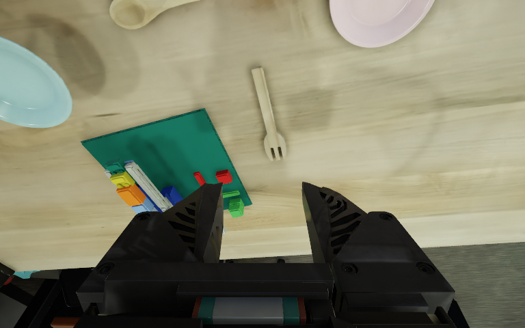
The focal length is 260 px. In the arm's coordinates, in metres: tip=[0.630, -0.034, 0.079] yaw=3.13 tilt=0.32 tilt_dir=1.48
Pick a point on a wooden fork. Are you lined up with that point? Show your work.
Wooden fork: pixel (274, 134)
Where the gripper would land: (266, 115)
Offset right in the picture ≈ 0.009 m
Offset up in the picture ≈ -0.025 m
Picture right, in the arm's axes = (cos(yaw), sin(yaw)) = (cos(3.13), sin(3.13)) = (-1.000, 0.012)
Picture up, in the arm's axes = (-sin(yaw), cos(yaw)) = (-0.012, -1.000)
Move = offset right × picture right + offset up × picture up = 0.009 × (-1.000, 0.012) + (-0.025) × (-0.012, -1.000) = (-0.009, 0.025) m
Target = tip + move = (0.630, -0.034) + (-0.009, 0.025) = (0.621, -0.009) m
Length of the move = √((-0.009)² + 0.025²) = 0.027 m
Lined up (within 0.02 m)? 0.027 ≥ 0.02, so no
